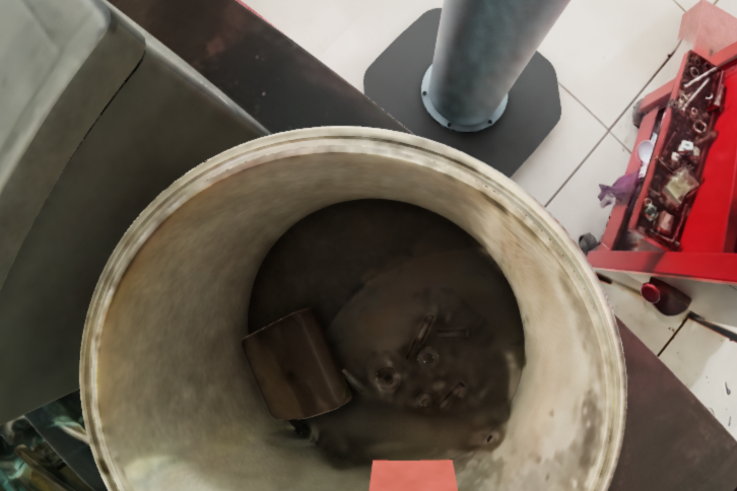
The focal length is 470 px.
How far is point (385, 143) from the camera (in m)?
0.14
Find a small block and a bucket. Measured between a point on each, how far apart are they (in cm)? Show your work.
Small block: at (313, 379), depth ≈ 26.8 cm
Bucket: at (151, 326), depth ≈ 17.0 cm
Offset across the image ≈ 5.9 cm
Depth offset = 26.8 − 17.0 = 9.8 cm
Distance = √(offset across the image² + depth offset²) = √(5.9² + 9.8²) = 11.4 cm
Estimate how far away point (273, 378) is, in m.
0.28
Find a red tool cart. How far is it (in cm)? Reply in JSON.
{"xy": [734, 237], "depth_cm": 58.7}
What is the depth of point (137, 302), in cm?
15.3
